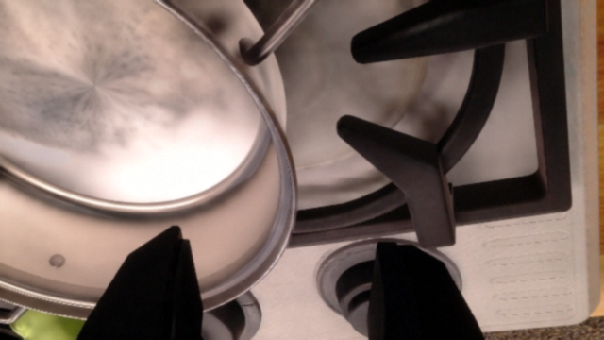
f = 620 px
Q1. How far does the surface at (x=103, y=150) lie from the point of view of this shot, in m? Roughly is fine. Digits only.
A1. 0.15

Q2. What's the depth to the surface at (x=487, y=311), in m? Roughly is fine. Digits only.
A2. 0.22

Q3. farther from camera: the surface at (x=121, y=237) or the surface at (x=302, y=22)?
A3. surface at (x=121, y=237)

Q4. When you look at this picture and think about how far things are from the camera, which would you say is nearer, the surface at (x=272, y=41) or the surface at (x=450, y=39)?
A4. surface at (x=272, y=41)

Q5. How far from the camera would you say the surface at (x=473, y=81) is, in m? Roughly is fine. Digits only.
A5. 0.14

